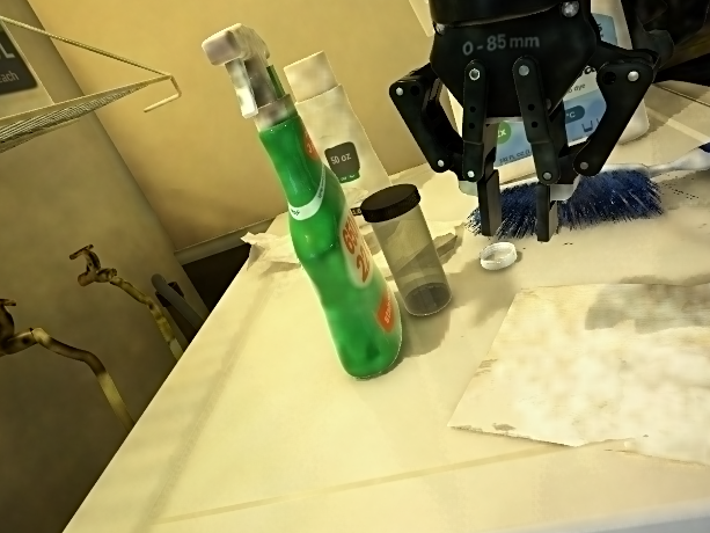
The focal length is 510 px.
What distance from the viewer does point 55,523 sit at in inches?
27.30

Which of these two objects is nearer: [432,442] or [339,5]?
[432,442]

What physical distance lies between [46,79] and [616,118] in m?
0.99

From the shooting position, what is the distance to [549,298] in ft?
1.29

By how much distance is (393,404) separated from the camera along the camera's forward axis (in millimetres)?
361

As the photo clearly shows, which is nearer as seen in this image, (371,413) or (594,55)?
(594,55)

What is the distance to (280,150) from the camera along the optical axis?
362mm

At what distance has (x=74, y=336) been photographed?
812 mm

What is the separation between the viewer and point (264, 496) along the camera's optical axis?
0.33 metres

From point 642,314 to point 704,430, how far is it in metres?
0.10

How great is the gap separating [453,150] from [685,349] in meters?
0.18

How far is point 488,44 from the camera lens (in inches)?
9.98

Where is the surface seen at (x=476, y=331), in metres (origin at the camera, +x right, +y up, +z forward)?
(0.095, -0.051, 0.397)

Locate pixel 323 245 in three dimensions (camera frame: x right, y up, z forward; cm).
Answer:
(-2.2, 1.5, 35.7)

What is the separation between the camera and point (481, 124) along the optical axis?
0.27 metres

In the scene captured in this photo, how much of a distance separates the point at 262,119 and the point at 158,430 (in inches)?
11.14

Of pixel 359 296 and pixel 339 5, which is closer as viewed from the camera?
pixel 359 296
